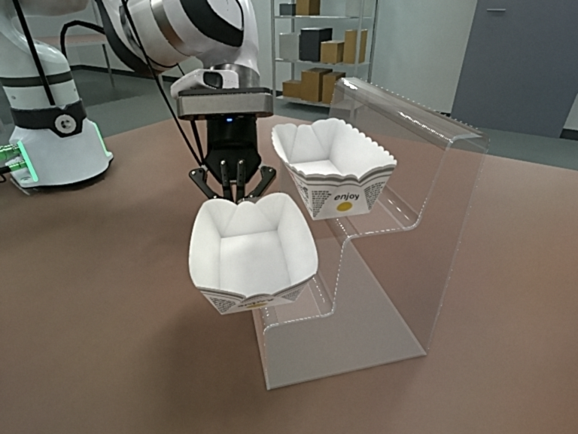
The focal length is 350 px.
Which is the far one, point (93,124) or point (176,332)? point (93,124)
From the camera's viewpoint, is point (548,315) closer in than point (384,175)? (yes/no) no
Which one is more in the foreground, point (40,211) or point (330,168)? point (330,168)
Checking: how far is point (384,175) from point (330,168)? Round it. ~0.10 m
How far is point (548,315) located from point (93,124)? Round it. ~0.84 m
